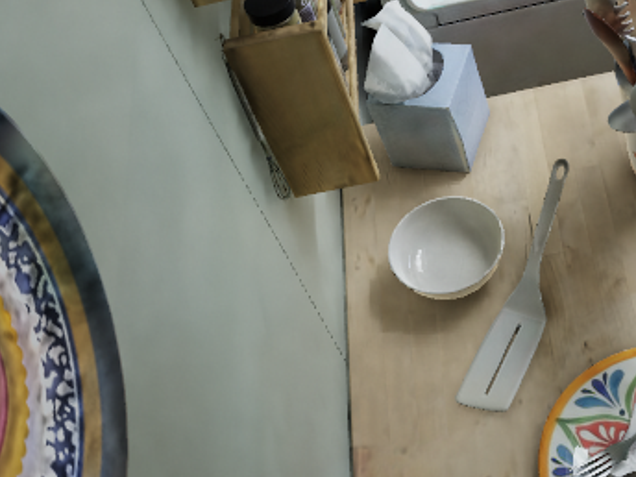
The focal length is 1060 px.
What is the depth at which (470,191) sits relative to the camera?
1.38 metres

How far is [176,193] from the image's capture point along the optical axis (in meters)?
0.84

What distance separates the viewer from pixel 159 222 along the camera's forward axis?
2.620 feet

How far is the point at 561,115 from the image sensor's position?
1.41 metres

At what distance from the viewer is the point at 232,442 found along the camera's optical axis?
85.5 centimetres

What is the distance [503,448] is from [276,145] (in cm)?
41.0

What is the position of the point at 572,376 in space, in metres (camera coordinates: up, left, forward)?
(-0.156, -0.285, 1.173)

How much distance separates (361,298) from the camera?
132.9 centimetres

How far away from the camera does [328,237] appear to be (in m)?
1.32

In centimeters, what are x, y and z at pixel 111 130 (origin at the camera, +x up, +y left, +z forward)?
(7.5, 13.9, 74.7)

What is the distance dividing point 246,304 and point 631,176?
59.3cm

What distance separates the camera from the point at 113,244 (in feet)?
2.34

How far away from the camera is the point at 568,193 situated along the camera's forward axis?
1.32 m

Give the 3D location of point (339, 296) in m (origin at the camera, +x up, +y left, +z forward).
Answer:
(-0.072, -0.027, 1.320)
